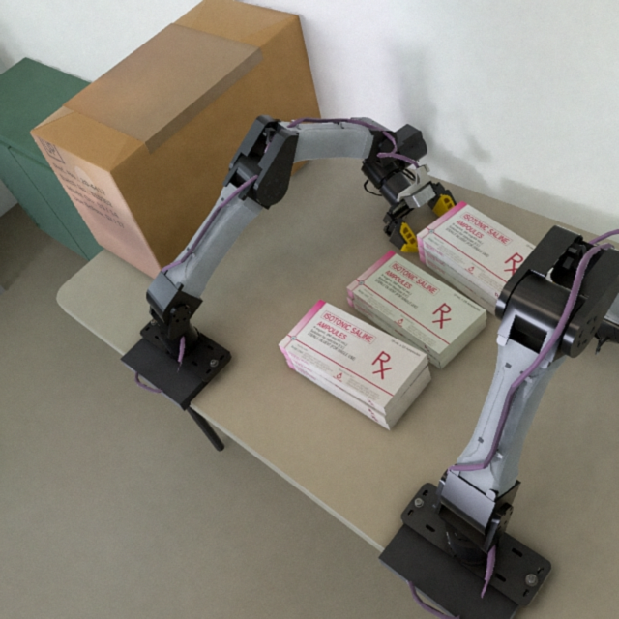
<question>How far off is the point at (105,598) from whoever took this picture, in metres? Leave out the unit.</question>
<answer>1.81</answer>
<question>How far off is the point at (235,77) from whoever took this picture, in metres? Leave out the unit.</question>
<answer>1.28</answer>
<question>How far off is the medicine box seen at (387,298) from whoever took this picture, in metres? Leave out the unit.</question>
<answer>1.19</answer>
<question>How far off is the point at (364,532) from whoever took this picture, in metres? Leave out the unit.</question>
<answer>0.99</answer>
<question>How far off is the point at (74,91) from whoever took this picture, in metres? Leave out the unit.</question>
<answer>2.25</answer>
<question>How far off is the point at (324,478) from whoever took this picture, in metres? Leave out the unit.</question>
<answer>1.06</answer>
